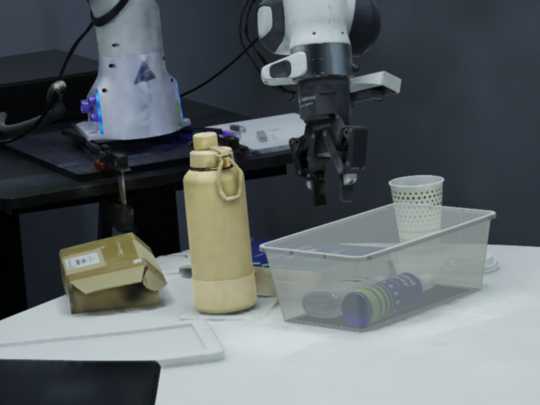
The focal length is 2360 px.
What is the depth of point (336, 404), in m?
2.96
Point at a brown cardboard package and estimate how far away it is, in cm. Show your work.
Location: (100, 265)
Edges: (61, 277), (159, 266)
Size in the image = √((159 − 61)² + (277 − 266)²) = 99 px
Actual size ≈ 14.9 cm
Depth = focal length × actual size / size in the image = 2360 × 14.9 / 99 = 355.2 cm
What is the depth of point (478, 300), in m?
3.45
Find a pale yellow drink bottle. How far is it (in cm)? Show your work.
Location: (230, 251)
Edges: (212, 167), (226, 312)
Size in the image = √((226 − 212)² + (312 − 167)²) = 146 px
Actual size ≈ 21.4 cm
Depth = focal length × actual size / size in the image = 2360 × 21.4 / 146 = 345.9 cm
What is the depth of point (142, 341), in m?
3.30
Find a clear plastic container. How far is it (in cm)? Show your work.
Location: (383, 252)
Edges: (278, 298), (488, 234)
Size in the image = √((488 − 278)² + (298 − 234)²) = 220 px
Actual size ≈ 33.6 cm
Depth = focal length × actual size / size in the image = 2360 × 33.6 / 220 = 360.4 cm
